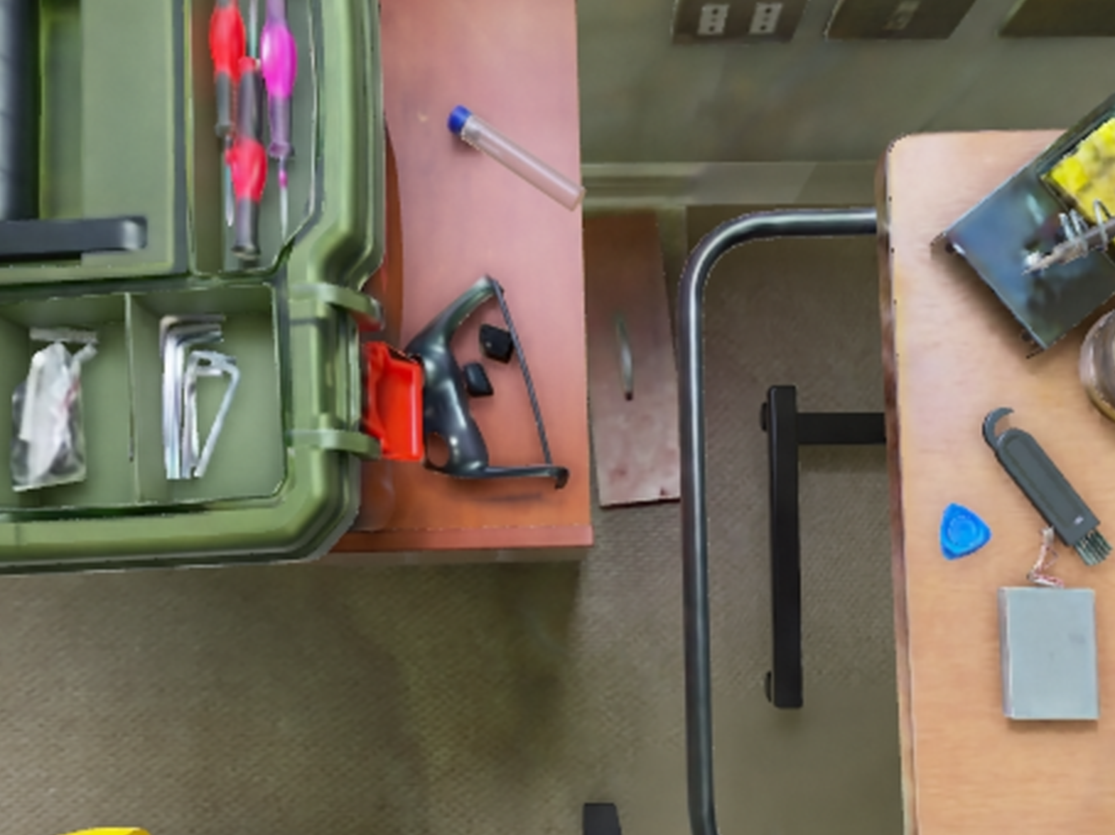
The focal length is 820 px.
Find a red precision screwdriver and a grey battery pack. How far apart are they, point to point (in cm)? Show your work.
Red precision screwdriver: pixel (246, 185), depth ≈ 36.3 cm
Grey battery pack: pixel (1052, 671), depth ≈ 37.9 cm
Offset across the image ≈ 42.4 cm
Depth offset = 37.9 - 36.3 = 1.6 cm
Straight-line distance = sqrt(offset across the image^2 + depth offset^2) = sqrt(42.4^2 + 1.6^2) = 42.4 cm
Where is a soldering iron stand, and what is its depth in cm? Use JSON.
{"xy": [1042, 224], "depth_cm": 38.5}
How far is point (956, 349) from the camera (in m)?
0.399
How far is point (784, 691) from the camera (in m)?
1.001
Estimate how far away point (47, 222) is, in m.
0.353
